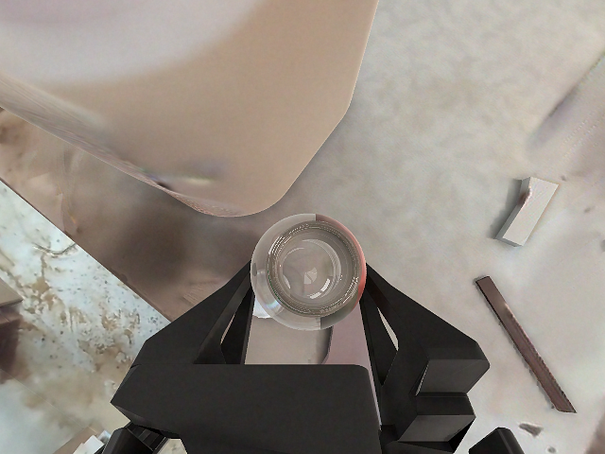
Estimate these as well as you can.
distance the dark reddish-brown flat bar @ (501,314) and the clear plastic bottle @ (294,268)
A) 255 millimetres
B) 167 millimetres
A

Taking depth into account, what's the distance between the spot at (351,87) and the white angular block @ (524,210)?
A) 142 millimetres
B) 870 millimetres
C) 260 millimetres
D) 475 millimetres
C

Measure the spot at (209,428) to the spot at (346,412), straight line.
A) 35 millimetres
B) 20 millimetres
A

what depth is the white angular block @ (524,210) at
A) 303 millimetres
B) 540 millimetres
A

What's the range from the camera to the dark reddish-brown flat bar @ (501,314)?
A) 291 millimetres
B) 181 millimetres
A

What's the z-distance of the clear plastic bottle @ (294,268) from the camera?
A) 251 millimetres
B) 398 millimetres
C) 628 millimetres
A

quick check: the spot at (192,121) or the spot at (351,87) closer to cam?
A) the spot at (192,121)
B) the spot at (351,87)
A

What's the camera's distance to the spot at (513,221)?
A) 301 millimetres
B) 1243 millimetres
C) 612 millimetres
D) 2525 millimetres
A

